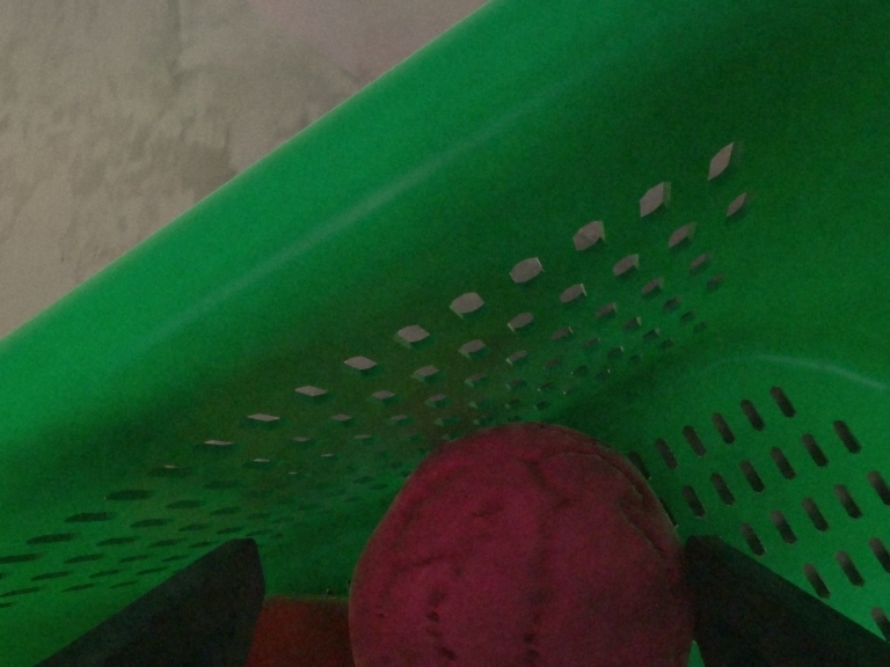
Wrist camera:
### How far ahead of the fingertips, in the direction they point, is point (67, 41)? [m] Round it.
0.16

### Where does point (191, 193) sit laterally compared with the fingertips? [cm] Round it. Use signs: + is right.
-10

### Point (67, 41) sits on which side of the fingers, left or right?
left

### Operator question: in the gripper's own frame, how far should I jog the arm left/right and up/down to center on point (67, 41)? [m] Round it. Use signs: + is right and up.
(-0.17, 0.11)

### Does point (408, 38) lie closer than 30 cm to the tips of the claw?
Yes.

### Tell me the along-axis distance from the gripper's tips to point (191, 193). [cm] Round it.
11

